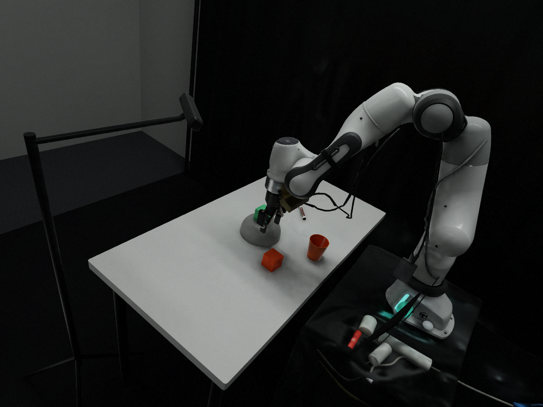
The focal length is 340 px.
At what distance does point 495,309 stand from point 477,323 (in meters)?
0.668

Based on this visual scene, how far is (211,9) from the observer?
2.257m

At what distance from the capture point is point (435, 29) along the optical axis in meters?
1.505

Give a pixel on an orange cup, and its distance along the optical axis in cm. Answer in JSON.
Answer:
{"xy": [317, 248], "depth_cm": 127.8}

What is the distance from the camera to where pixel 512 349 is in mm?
1179

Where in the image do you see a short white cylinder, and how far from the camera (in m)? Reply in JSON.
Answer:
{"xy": [366, 323], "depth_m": 1.018}

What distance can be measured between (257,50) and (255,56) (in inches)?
1.85

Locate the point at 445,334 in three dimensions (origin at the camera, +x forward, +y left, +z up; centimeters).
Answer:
(105.5, -54.2, -40.8)

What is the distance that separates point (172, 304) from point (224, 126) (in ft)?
5.685

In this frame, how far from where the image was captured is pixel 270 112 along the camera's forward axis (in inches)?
88.14

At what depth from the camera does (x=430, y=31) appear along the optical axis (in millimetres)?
1525

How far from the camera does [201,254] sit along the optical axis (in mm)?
1242

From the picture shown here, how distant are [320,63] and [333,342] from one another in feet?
5.018

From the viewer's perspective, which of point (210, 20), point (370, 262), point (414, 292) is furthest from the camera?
point (210, 20)

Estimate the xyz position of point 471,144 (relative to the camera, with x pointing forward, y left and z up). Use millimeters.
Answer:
(832, -491, 145)

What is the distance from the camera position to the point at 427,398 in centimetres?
88.6

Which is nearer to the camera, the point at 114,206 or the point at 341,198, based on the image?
the point at 341,198

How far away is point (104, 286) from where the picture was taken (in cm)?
192.4

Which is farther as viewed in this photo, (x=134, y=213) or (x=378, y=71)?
(x=134, y=213)

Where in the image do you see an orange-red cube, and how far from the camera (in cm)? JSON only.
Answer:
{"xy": [273, 262], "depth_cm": 120.7}
